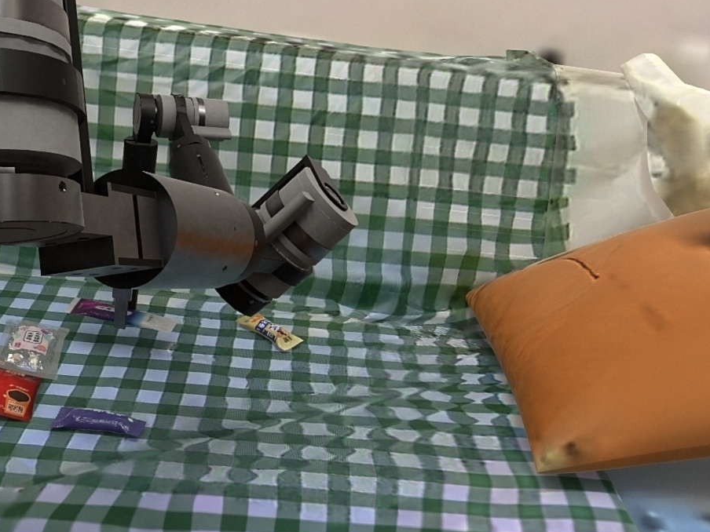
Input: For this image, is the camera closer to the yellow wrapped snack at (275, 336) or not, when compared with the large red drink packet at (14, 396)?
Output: No.
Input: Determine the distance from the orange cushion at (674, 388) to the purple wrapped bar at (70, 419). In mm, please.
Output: The orange cushion at (674, 388) and the purple wrapped bar at (70, 419) are 736 mm apart.
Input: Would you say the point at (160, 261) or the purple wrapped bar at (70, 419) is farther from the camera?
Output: Comparing the purple wrapped bar at (70, 419) and the point at (160, 261), the more distant object is the purple wrapped bar at (70, 419).
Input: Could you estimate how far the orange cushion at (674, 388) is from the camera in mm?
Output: The photo places the orange cushion at (674, 388) at a depth of 1011 mm.
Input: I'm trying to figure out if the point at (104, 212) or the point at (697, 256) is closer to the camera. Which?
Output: Of the point at (104, 212) and the point at (697, 256), the shallower in depth is the point at (104, 212).
